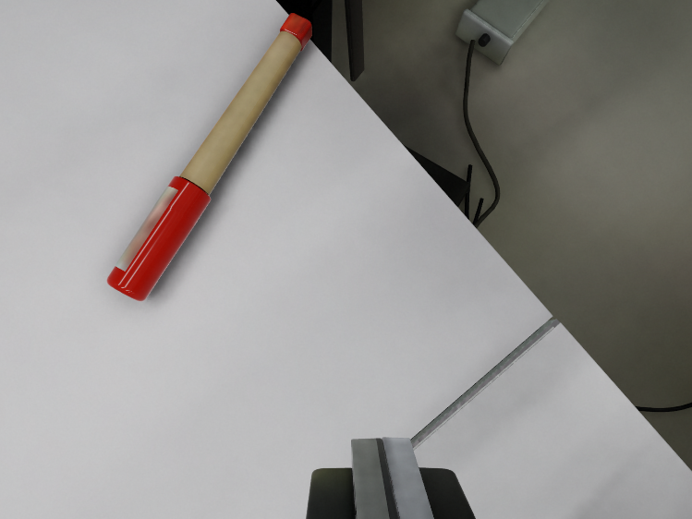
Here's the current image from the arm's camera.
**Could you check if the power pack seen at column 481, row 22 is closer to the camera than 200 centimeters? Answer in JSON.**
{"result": true}

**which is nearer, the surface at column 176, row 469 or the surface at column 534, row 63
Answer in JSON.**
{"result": "surface at column 176, row 469"}

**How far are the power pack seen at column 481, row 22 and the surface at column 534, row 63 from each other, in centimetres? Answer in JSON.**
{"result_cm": 14.9}

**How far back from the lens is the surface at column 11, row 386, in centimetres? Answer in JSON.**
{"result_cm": 19.4}

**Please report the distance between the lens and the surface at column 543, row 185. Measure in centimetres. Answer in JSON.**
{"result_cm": 100.0}

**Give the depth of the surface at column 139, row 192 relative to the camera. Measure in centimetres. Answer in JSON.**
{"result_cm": 21.1}

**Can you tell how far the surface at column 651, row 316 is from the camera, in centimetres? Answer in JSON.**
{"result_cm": 95.7}

